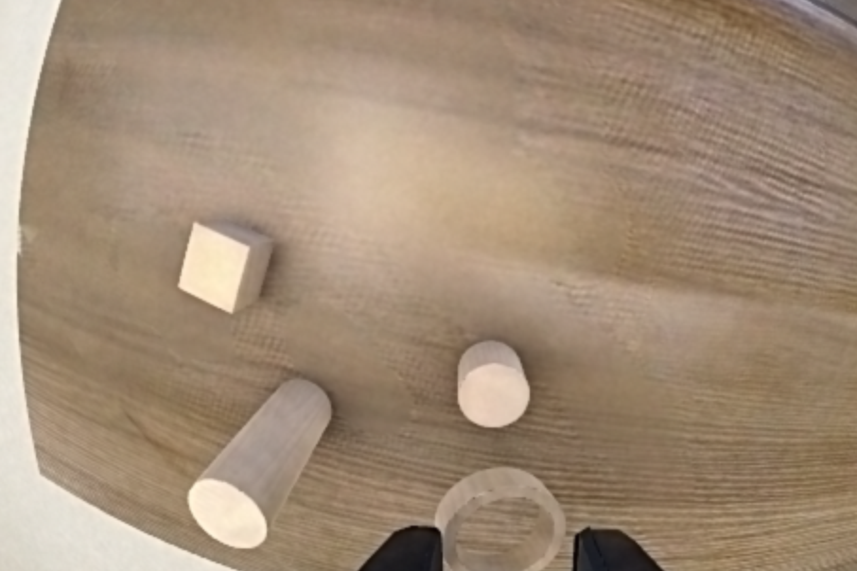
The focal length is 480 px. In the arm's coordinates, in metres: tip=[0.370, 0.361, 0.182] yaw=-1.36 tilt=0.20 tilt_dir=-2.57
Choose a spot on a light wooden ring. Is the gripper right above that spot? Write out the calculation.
Light wooden ring: at (500, 484)
Where the gripper would land: (489, 416)
Error right in the image ≈ -0.002 m
Error up in the image ≈ 0.017 m (measured in the arm's xy plane; from this camera angle, the point appears below the landing spot)
Image right, in the arm's axes = (cos(yaw), sin(yaw)) = (cos(-1.36), sin(-1.36)) = (0.209, -0.978)
Image up, in the arm's axes = (-sin(yaw), cos(yaw)) = (0.978, 0.209)
Move = error right * image right + error up * image up = -0.002 * (0.209, -0.978) + 0.017 * (0.978, 0.209) = (0.016, 0.006) m
Target = tip + move = (0.370, 0.361) + (0.016, 0.006) = (0.386, 0.367) m
Length of the move = sqrt(0.016^2 + 0.006^2) = 0.017 m
Lined up (within 0.02 m)? 0.017 < 0.02, so yes
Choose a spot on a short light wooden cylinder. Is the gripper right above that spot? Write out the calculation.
Short light wooden cylinder: at (504, 379)
Where the gripper would land: (489, 416)
Error right in the image ≈ 0.005 m
Error up in the image ≈ 0.032 m
Image right, in the arm's axes = (cos(yaw), sin(yaw)) = (cos(-1.36), sin(-1.36)) = (0.209, -0.978)
Image up, in the arm's axes = (-sin(yaw), cos(yaw)) = (0.978, 0.209)
Move = error right * image right + error up * image up = 0.005 * (0.209, -0.978) + 0.032 * (0.978, 0.209) = (0.032, 0.002) m
Target = tip + move = (0.370, 0.361) + (0.032, 0.002) = (0.402, 0.363) m
Length of the move = sqrt(0.032^2 + 0.002^2) = 0.032 m
Lined up (within 0.02 m)? 0.032 >= 0.02, so no
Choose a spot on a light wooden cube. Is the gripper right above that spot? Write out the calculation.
Light wooden cube: at (233, 280)
Where the gripper would land: (489, 416)
Error right in the image ≈ -0.106 m
Error up in the image ≈ 0.071 m
Image right, in the arm's axes = (cos(yaw), sin(yaw)) = (cos(-1.36), sin(-1.36)) = (0.209, -0.978)
Image up, in the arm's axes = (-sin(yaw), cos(yaw)) = (0.978, 0.209)
Move = error right * image right + error up * image up = -0.106 * (0.209, -0.978) + 0.071 * (0.978, 0.209) = (0.047, 0.119) m
Target = tip + move = (0.370, 0.361) + (0.047, 0.119) = (0.417, 0.480) m
Length of the move = sqrt(0.047^2 + 0.119^2) = 0.128 m
Lined up (within 0.02 m)? 0.128 >= 0.02, so no
